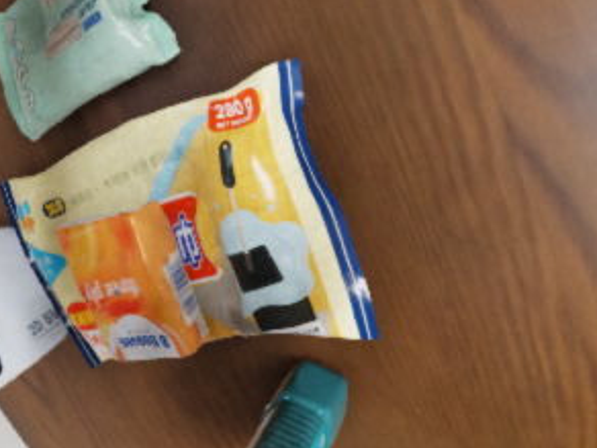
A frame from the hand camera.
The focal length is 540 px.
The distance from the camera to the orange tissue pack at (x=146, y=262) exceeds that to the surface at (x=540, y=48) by 31 millimetres.
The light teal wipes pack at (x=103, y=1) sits 230 millimetres from the camera.
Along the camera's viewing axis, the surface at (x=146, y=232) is 228 millimetres out.
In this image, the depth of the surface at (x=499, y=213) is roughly 231 millimetres.
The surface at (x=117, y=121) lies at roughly 290 millimetres from the camera.
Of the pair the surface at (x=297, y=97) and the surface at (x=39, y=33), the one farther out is the surface at (x=39, y=33).
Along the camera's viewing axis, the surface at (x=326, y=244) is 232 millimetres out.
